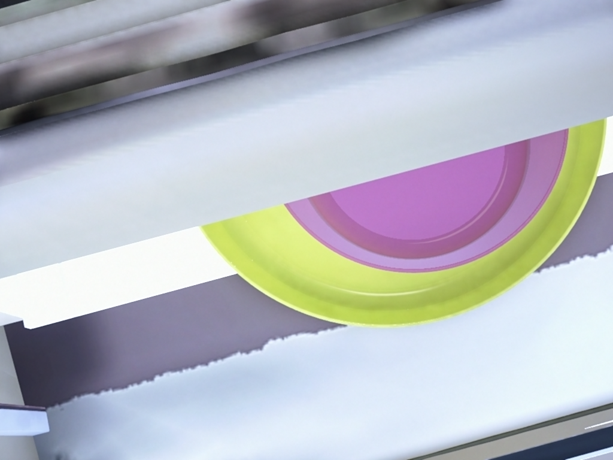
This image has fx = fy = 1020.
In terms of distance to the camera, between point [581, 75] and point [564, 15] the larger belongs to point [581, 75].
The camera is separated from point [510, 256] by 43.1 cm.
Point [510, 256] and point [564, 15] sit about 26.8 cm from each other.
The 3D distance between point [452, 97] and point [113, 22] comes to 6.3 cm.
